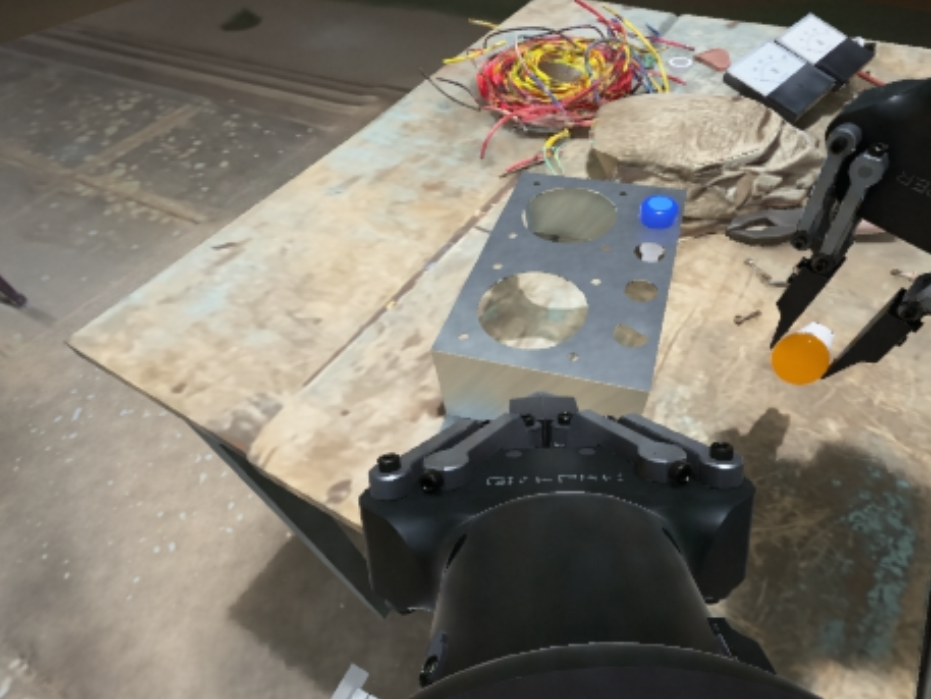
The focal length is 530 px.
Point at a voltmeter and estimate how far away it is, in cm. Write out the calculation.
Location: (769, 70)
Edge pixels: (740, 59), (814, 103)
Size in pixels = sqrt((814 - 740)^2 + (103 - 59)^2) = 86 px
Physical size: about 9.0 cm
Depth = focal length * physical size / size in pixels = 530 * 9.0 / 86 = 55.5 cm
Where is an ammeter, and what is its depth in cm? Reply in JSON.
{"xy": [809, 43], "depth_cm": 58.2}
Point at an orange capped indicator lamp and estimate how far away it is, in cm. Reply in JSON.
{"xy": [809, 353], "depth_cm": 26.9}
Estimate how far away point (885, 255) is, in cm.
45.0
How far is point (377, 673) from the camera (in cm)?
93.9
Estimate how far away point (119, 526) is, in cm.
113.5
